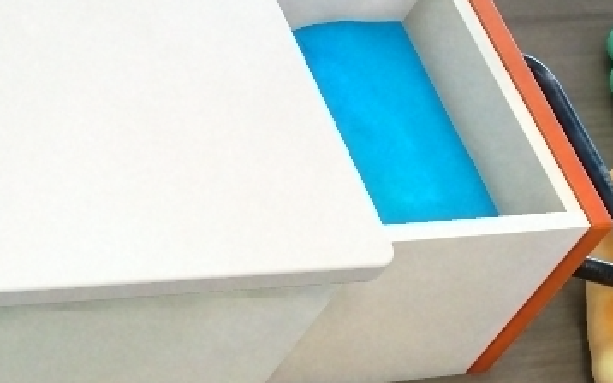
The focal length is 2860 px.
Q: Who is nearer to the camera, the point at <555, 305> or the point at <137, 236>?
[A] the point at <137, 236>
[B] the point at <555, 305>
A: A
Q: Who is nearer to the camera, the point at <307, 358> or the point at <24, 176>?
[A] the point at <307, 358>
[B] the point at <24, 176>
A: B
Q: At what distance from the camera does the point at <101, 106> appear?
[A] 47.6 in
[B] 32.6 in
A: B
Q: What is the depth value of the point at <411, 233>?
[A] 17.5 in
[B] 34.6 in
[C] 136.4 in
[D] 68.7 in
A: B
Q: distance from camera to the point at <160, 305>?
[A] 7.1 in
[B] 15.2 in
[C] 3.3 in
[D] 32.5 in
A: D
